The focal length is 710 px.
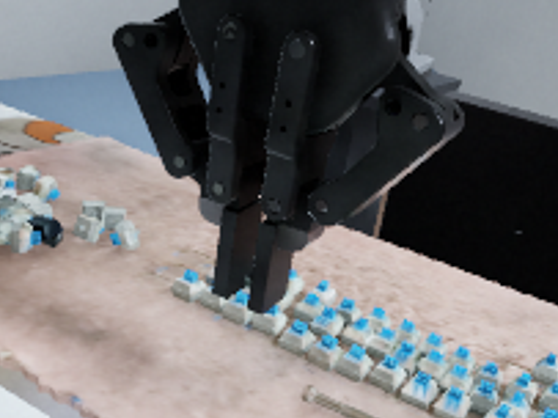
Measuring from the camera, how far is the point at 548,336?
17.00 inches

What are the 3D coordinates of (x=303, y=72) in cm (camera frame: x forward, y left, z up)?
(23.1, -0.9, 4.4)

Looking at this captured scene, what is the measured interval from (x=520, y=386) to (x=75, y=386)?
0.708 feet

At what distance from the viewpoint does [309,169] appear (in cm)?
25.5

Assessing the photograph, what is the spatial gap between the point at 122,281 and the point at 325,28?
0.778ft

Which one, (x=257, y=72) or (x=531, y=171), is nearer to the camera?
(x=257, y=72)

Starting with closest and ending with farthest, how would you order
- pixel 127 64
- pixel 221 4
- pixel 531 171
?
pixel 221 4 < pixel 127 64 < pixel 531 171

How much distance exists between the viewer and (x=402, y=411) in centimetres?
33.9

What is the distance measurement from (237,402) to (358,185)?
0.141m

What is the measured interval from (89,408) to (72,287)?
107 millimetres

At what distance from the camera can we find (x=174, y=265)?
0.447m

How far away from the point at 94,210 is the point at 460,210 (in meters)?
0.659

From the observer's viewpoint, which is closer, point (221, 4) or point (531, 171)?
point (221, 4)

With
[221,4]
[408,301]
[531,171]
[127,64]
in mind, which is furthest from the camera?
[531,171]

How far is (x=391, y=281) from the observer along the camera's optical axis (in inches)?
18.58

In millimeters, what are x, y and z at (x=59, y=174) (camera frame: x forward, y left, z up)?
(559, 165, 26)

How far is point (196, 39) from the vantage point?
25.5 centimetres

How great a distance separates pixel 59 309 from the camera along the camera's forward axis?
0.381 meters

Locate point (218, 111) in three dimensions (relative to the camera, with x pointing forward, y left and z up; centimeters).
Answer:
(25.1, 2.0, 3.4)

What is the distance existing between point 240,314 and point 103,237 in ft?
0.421

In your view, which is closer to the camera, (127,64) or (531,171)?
(127,64)

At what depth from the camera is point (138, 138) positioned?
5.823 ft

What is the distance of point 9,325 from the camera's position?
0.361 meters
